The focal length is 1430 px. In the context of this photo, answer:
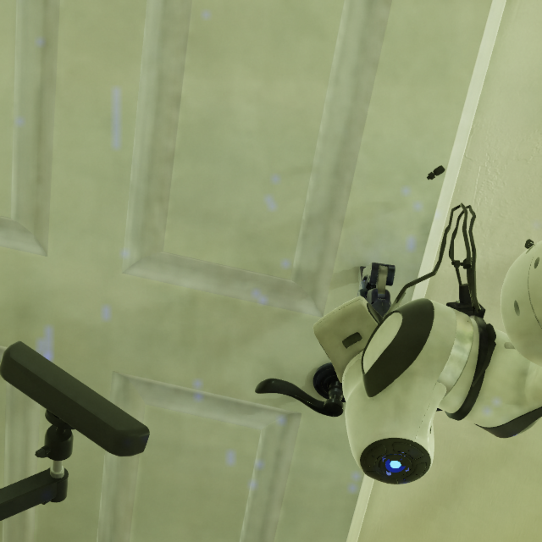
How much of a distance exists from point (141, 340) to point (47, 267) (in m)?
0.156

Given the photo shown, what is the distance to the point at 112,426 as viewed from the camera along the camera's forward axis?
4.347 ft

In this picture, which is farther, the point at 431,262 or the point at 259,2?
the point at 431,262

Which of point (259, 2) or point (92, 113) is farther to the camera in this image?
point (92, 113)

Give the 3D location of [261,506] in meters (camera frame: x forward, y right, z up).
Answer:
(2.014, -0.014, -0.332)

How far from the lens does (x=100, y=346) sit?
1858 millimetres

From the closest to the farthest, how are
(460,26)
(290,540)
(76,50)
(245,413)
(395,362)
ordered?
1. (395,362)
2. (460,26)
3. (76,50)
4. (245,413)
5. (290,540)

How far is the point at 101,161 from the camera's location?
166.9 cm

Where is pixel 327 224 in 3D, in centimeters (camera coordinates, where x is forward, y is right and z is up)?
(168.3, 6.6, 5.4)

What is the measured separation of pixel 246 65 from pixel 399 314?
34.1cm

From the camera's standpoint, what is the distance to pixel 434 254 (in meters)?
1.983

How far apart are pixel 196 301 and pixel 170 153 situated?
0.219 meters

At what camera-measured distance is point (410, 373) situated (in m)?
1.378

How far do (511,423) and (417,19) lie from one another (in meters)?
0.427

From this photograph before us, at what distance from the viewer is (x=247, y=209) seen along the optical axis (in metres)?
1.676

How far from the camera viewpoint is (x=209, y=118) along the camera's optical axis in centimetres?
160.5

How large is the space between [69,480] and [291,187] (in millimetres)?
637

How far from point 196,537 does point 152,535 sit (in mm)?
67

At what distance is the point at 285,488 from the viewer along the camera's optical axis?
196.8 cm

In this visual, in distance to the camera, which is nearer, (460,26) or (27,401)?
(460,26)

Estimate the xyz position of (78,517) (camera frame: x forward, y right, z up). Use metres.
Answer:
(2.084, -0.281, -0.359)

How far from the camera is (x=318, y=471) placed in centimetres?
193.5

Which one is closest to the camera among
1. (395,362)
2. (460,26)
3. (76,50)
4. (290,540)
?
(395,362)
